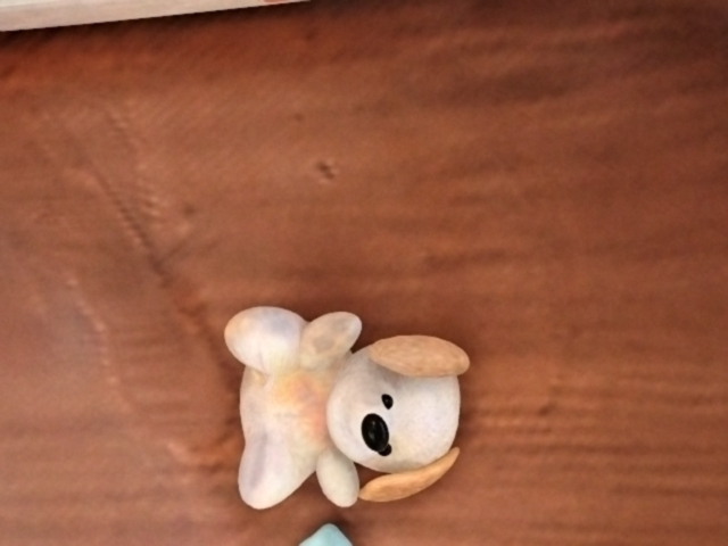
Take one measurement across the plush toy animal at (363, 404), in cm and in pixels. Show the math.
Physical size ≈ 5.7 cm
Edge pixels: (240, 408), (460, 402)
Apparent size = √((460 - 240)² + (408 - 402)²) = 220 px
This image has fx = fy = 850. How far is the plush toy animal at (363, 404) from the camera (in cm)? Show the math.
Distance = focal length · physical size / apparent size = 850 · 5.7 / 220 = 22.0 cm
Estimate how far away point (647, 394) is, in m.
0.23
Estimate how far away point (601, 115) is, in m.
0.23
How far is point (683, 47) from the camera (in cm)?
23.3
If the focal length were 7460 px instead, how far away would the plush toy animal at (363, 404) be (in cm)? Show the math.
Distance = focal length · physical size / apparent size = 7460 · 5.7 / 220 = 193.3 cm
